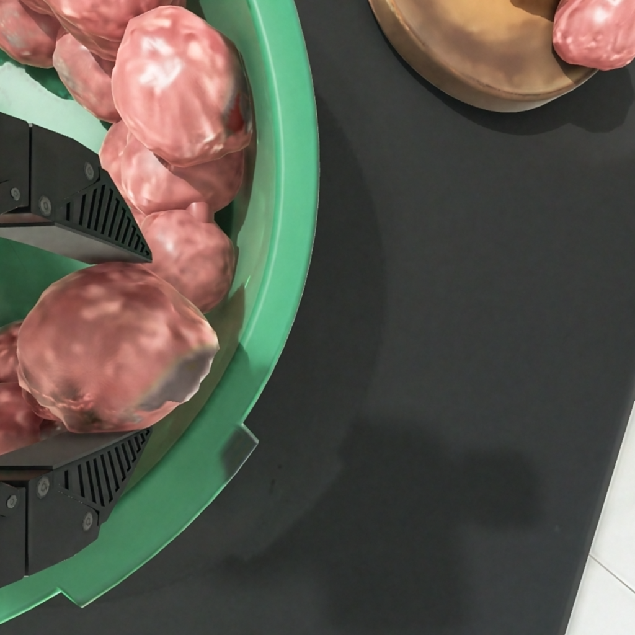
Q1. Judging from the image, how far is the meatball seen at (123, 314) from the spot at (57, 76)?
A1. My estimate is 26.2 centimeters.

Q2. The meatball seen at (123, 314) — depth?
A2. 15.9 centimeters from the camera.

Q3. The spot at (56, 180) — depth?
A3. 13.2 centimeters, roughly.

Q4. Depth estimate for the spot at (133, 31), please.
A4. Somewhere near 21.1 centimeters.

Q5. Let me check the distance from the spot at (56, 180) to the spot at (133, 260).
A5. Roughly 5.8 centimeters in a straight line.

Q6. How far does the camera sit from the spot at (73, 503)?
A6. The camera is 13.7 centimeters from the spot at (73, 503).

